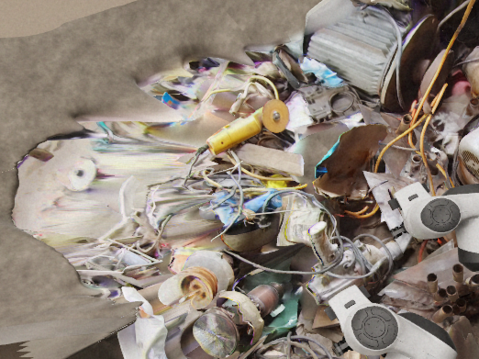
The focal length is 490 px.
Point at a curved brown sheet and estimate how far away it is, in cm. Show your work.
Pixel: (339, 162)
Endpoints: (334, 198), (360, 125)
Span in the image = √((360 - 334)² + (198 - 125)²) = 77 px
Actual span ≈ 20.1 cm
Depth = focal length × actual span / span in the image = 490 × 20.1 / 77 = 127.9 cm
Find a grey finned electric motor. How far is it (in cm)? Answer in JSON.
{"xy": [359, 32], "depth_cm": 140.6}
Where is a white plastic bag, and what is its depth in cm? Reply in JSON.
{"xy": [142, 351], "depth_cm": 125.4}
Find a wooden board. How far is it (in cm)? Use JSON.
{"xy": [279, 163], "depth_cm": 148.6}
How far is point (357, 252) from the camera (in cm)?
129.1
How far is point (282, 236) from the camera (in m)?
1.360
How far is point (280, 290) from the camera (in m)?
1.405
